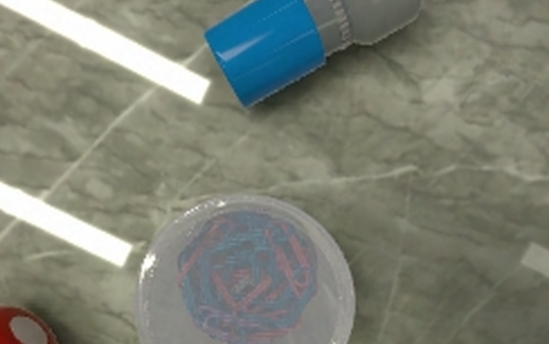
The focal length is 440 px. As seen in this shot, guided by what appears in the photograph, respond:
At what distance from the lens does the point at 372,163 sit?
16.8 centimetres

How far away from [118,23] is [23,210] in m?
0.078

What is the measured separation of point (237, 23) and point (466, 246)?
116mm

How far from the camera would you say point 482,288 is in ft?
0.554

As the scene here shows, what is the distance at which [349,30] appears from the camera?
0.145 meters

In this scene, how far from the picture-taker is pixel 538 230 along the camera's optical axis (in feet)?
0.558

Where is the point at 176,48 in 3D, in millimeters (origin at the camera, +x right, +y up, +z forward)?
(-36, 44, 167)

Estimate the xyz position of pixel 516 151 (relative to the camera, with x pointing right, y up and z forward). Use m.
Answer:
(0.090, 0.006, 0.170)

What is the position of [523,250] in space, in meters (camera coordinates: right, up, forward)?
(0.095, -0.031, 0.170)

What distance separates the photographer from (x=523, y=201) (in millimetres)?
170

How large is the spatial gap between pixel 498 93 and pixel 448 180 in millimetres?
36

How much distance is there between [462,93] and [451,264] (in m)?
0.064

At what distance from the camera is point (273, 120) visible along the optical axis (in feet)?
0.549

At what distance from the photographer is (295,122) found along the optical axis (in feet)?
0.550

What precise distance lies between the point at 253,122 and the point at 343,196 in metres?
0.044

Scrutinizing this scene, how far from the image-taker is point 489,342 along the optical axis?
0.553ft

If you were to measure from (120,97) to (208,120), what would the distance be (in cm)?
3.3

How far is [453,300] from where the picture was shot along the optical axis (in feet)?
0.552
